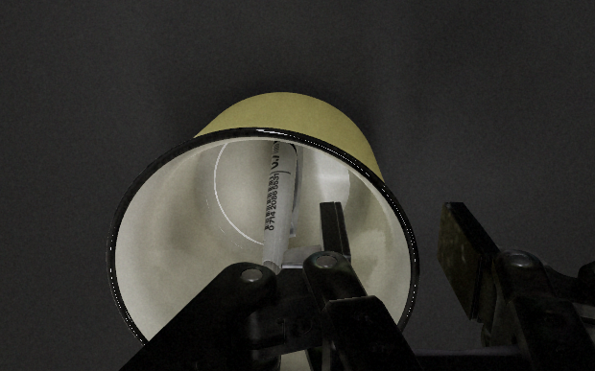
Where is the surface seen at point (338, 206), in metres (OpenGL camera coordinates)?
(0.013, -0.007, -0.165)

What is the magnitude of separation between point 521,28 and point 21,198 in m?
0.241

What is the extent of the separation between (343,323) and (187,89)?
15.6cm

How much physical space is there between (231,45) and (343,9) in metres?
0.049

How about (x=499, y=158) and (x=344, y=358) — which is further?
(x=499, y=158)

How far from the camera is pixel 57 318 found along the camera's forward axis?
0.275 meters

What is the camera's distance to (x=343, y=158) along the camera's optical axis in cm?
14.0

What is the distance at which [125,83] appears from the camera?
0.737ft

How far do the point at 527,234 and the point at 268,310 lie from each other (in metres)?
0.167

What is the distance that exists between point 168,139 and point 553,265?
19.2 cm

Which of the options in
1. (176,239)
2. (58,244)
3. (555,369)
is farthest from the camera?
(58,244)

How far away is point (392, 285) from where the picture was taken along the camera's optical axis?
165 millimetres

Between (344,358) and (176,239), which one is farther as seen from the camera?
(176,239)

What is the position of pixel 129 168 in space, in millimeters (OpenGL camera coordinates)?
(-79, 8, -240)

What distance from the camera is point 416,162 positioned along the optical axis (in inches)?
9.05

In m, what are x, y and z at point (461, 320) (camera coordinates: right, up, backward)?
(0.083, -0.069, -0.260)

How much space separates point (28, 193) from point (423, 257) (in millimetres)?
195

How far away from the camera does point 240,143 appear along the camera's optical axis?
222mm

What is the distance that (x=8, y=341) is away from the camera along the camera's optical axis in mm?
284

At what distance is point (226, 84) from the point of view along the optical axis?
222mm

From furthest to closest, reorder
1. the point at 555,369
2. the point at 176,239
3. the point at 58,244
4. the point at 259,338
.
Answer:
the point at 58,244 > the point at 176,239 > the point at 259,338 > the point at 555,369

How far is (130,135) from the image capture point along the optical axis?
234 mm
